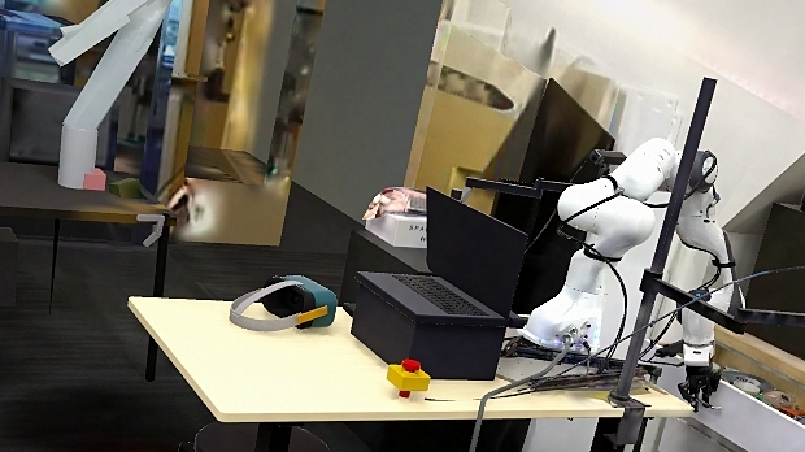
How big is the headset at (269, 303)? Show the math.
Actual size ≈ 25.6 cm
Endpoints: (231, 306), (337, 300)
Size in pixels = √((337 − 231)² + (306 − 300)²) = 106 px
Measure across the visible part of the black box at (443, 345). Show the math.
Actual size ≈ 37.2 cm
Endpoints: (353, 318), (498, 362)
Size in pixels = √((498 − 353)² + (362 − 318)²) = 152 px
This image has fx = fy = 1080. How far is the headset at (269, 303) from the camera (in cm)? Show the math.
Distance = focal length × actual size / size in pixels = 1080 × 25.6 / 106 = 260.8 cm
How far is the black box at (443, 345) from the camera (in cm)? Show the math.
Distance = focal length × actual size / size in pixels = 1080 × 37.2 / 152 = 264.3 cm
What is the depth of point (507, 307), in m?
2.453
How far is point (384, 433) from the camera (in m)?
4.146
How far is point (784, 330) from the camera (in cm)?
329.1
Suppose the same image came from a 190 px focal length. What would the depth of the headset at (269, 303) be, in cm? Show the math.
Distance = focal length × actual size / size in pixels = 190 × 25.6 / 106 = 45.9 cm
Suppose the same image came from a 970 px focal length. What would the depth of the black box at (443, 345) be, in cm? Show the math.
Distance = focal length × actual size / size in pixels = 970 × 37.2 / 152 = 237.4 cm
